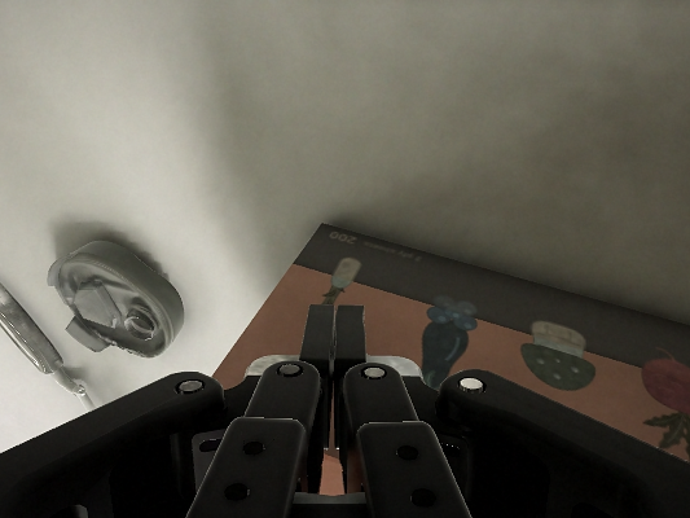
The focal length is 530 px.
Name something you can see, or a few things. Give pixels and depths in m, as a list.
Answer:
- grey flask lid (89, 276): 0.334 m

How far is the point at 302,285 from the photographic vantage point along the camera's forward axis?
0.743 ft

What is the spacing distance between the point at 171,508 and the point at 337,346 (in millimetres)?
46

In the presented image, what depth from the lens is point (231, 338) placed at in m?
0.34

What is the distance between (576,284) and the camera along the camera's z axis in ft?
0.78

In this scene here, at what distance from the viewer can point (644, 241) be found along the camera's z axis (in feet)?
0.71

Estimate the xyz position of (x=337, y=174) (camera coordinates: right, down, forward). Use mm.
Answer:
(-4, -40, 248)

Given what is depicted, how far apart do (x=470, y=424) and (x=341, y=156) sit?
169 mm

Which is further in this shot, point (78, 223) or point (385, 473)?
point (78, 223)

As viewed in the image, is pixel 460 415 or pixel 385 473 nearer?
pixel 385 473

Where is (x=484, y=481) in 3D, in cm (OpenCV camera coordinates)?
(2.6, 4.2, 9.9)

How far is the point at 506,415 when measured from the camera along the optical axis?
9.0cm

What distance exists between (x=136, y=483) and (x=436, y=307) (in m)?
0.15

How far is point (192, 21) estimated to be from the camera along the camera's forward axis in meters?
0.23

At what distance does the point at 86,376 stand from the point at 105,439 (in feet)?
1.32

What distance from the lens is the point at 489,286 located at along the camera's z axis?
0.782ft

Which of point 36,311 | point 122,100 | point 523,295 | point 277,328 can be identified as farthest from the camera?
point 36,311

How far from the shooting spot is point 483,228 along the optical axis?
0.783ft
